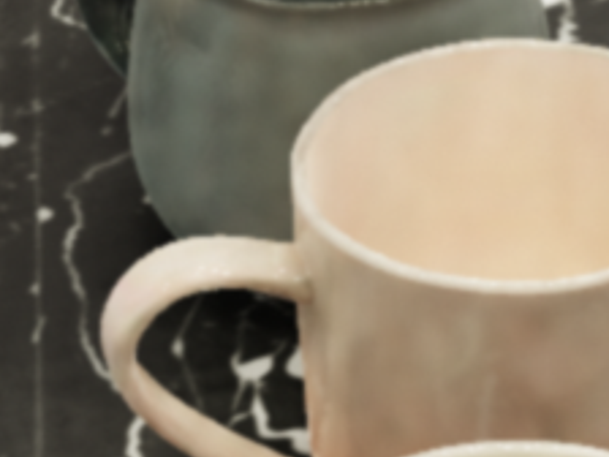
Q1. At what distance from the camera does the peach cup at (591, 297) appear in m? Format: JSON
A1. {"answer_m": 0.548}

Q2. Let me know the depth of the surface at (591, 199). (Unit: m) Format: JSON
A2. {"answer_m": 0.630}

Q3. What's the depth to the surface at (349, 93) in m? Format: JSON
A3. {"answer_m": 0.603}

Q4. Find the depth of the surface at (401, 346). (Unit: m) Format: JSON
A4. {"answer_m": 0.561}

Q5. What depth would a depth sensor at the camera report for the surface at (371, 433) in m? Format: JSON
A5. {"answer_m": 0.580}

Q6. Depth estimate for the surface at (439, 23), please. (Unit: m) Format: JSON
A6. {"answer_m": 0.638}

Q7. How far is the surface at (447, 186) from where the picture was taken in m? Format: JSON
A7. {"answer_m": 0.631}

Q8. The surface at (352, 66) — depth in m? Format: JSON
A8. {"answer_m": 0.636}

